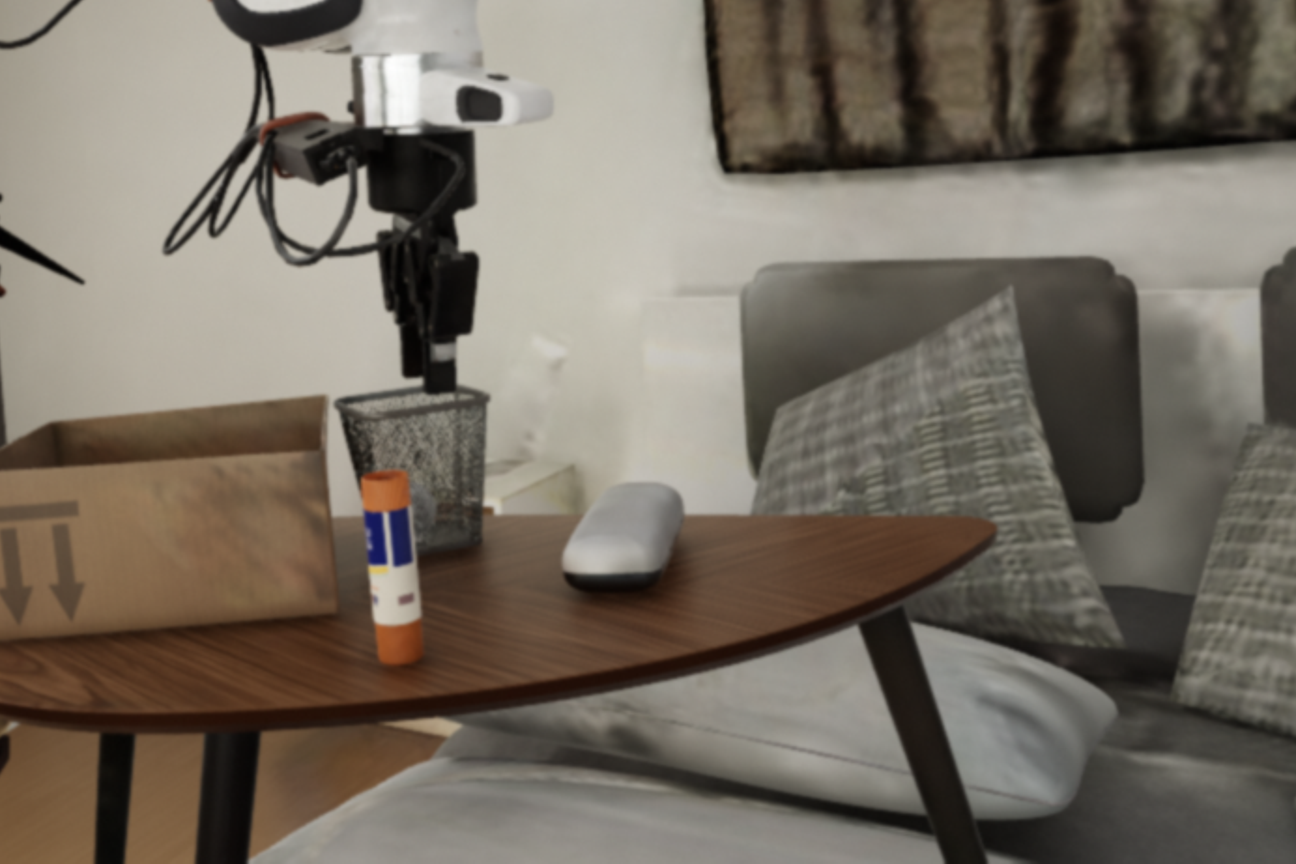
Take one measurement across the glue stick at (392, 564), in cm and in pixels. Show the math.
True size: about 8.4 cm
Edges: (383, 471), (398, 624)
Size in the image = sqrt((398 - 383)^2 + (624 - 471)^2) = 154 px
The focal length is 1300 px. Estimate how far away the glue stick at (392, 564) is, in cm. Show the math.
Depth = focal length * true size / size in the image = 1300 * 8.4 / 154 = 70.9 cm
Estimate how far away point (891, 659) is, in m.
0.836
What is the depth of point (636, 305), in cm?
261.8
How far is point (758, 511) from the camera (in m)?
1.949
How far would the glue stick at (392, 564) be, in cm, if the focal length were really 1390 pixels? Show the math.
Depth = focal length * true size / size in the image = 1390 * 8.4 / 154 = 75.8 cm
